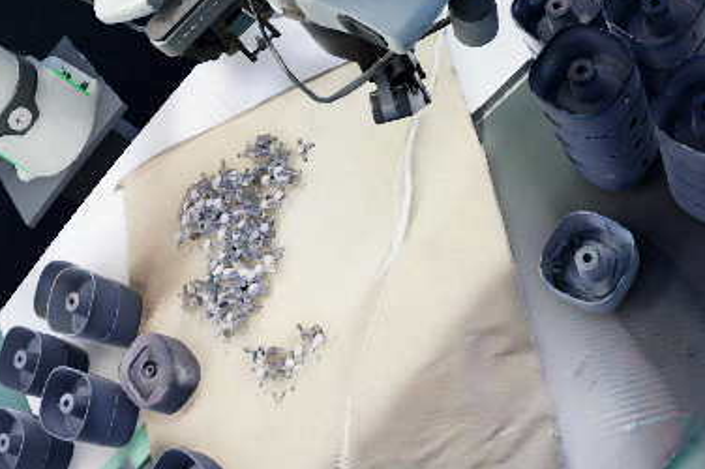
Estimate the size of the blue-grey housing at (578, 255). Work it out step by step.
True size ≈ 8.7 cm
Edge pixels: (548, 240), (631, 281)
Apparent size = √((631 - 548)² + (281 - 240)²) = 93 px
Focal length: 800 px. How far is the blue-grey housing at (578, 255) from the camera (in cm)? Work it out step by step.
Depth = focal length × true size / apparent size = 800 × 8.7 / 93 = 74.8 cm
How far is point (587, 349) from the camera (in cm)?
72.1
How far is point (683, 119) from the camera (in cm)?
62.9
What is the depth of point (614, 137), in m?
0.664
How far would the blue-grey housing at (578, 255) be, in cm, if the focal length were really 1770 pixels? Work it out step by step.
Depth = focal length × true size / apparent size = 1770 × 8.7 / 93 = 165.6 cm
